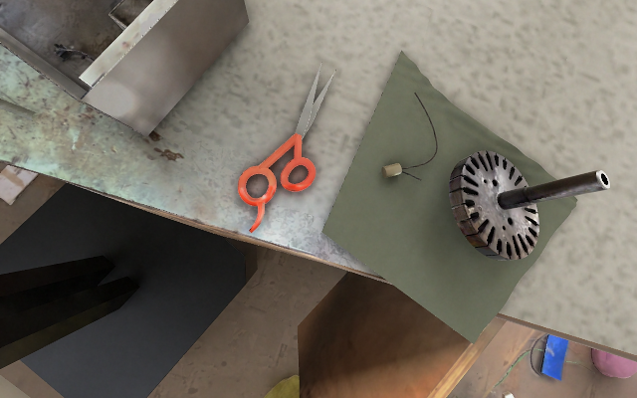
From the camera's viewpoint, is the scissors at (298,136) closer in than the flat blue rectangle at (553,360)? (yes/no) Yes.
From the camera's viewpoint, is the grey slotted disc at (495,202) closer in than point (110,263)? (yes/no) Yes.
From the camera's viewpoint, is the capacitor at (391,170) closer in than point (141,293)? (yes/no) Yes.
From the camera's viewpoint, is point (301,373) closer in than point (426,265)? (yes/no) No.
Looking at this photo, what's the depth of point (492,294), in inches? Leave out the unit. 9.5
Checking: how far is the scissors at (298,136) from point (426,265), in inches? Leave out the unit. 7.3
